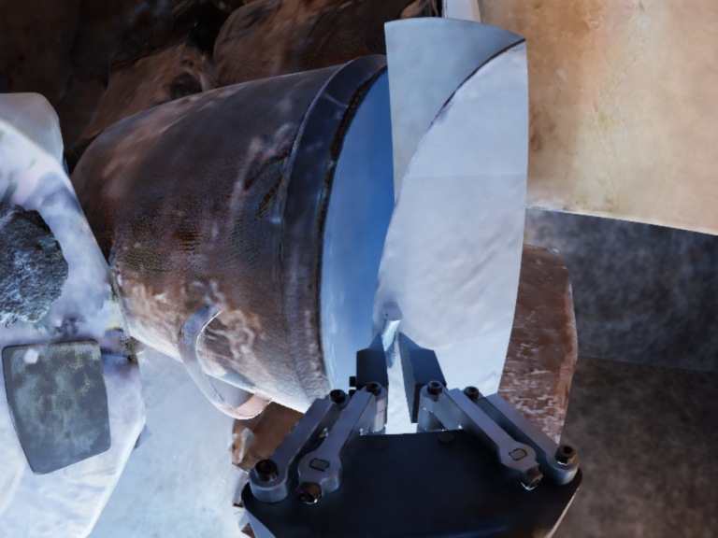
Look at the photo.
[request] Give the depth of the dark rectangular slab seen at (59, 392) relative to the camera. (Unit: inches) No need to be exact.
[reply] 11 in
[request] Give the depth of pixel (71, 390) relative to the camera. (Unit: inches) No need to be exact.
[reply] 11 in
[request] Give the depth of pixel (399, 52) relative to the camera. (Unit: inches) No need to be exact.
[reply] 8 in
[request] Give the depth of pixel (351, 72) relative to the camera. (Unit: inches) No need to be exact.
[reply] 10 in
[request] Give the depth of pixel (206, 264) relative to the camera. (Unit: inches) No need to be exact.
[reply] 10 in
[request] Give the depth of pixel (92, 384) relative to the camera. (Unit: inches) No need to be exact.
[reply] 12 in
